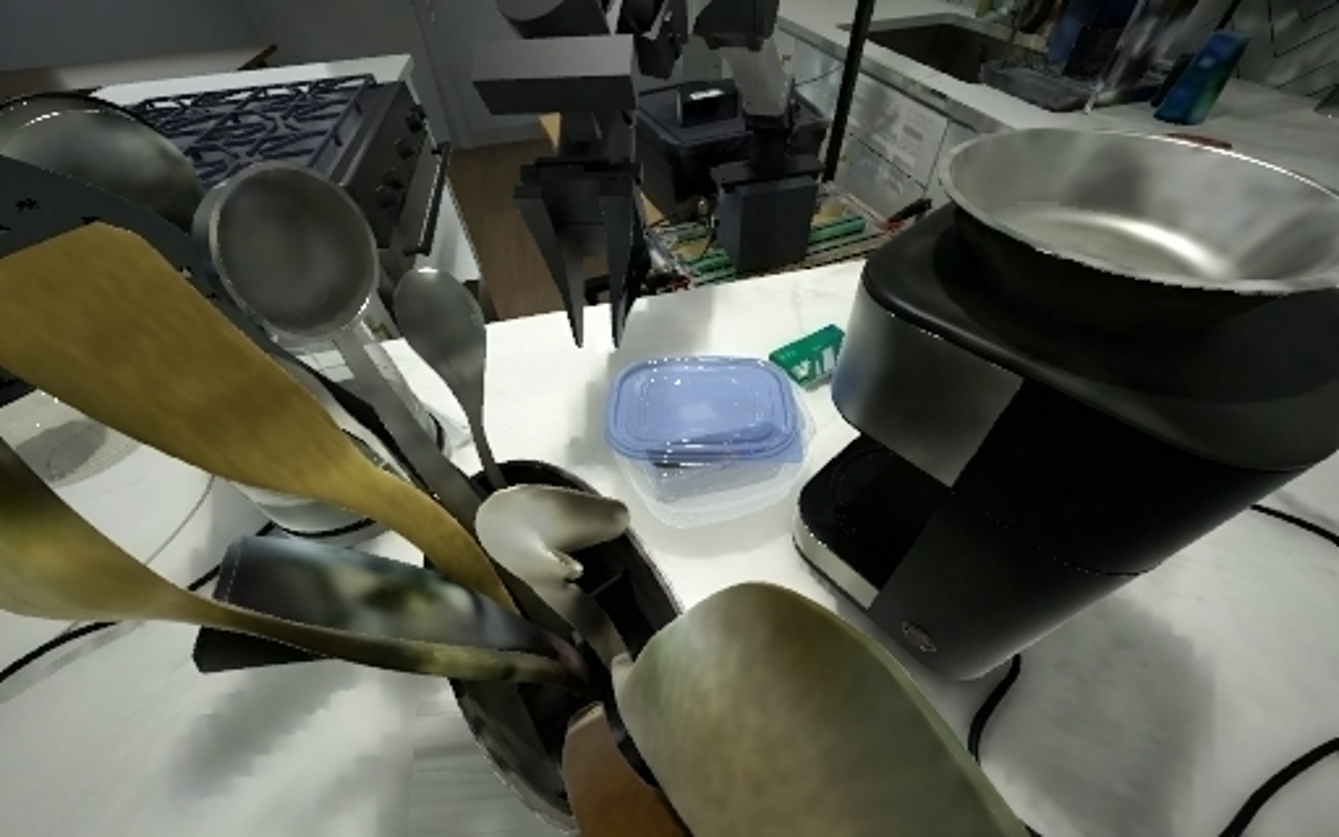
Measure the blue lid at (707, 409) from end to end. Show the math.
Physical size ≈ 15.7 cm
Edges: (606, 409), (797, 409)
Apparent size = 797 - 606 = 191 px
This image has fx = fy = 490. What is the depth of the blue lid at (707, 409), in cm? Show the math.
Distance from the camera = focal length × physical size / apparent size = 490 × 15.7 / 191 = 40.3 cm
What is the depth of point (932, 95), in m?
1.172
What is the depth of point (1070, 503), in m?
0.192
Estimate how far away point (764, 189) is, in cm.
85.0
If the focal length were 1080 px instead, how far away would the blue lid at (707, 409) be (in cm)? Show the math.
Distance from the camera = focal length × physical size / apparent size = 1080 × 15.7 / 191 = 88.8 cm
